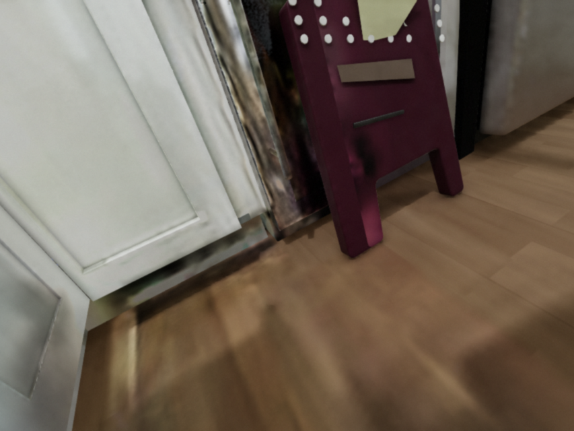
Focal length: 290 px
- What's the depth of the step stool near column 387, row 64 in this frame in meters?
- about 0.529m
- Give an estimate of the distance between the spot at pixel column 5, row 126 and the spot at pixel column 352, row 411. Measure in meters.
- about 0.585m
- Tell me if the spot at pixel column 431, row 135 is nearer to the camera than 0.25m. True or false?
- false
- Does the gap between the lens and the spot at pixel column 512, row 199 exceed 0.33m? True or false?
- true
